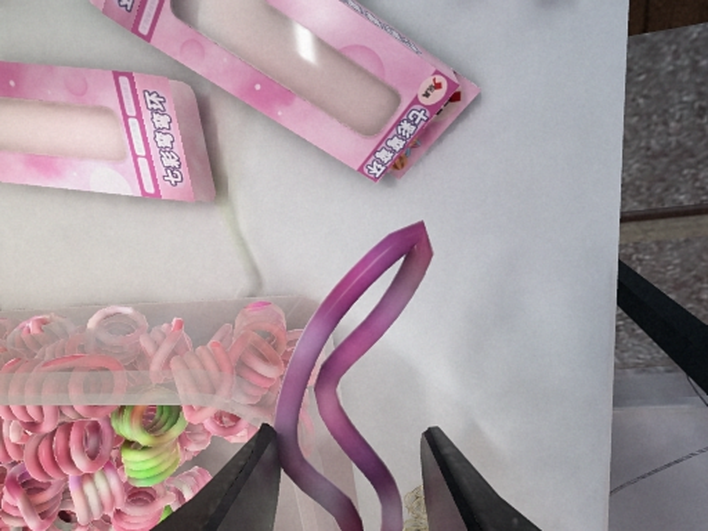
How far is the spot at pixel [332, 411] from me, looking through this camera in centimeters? Approx. 12 cm.
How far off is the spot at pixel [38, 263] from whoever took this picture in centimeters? Approx. 34 cm.
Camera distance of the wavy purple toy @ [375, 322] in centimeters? Approx. 11 cm.
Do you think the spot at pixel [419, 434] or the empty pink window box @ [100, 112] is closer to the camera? The empty pink window box @ [100, 112].
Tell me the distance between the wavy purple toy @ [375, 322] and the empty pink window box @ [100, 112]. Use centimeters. Approx. 25 cm.
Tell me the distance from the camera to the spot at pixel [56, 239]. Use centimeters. Approx. 33 cm.
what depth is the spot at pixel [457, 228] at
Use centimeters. Approx. 28 cm.
